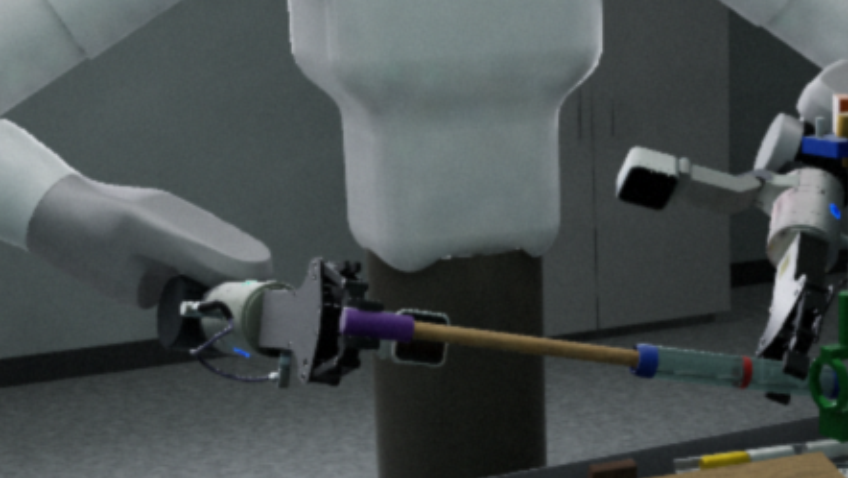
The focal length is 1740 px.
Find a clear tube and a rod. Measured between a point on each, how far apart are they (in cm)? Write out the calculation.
Clear tube: at (766, 375), depth ≈ 127.5 cm
Rod: at (353, 327), depth ≈ 117.0 cm
Difference across the image ≈ 29.2 cm
Depth difference = 127.5 − 117.0 = 10.5 cm
Distance = √(difference across the image² + depth difference²) = √(29.2² + 10.5²) = 31.0 cm
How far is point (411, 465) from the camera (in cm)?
165.9
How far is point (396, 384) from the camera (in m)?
1.643
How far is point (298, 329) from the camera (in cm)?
123.8
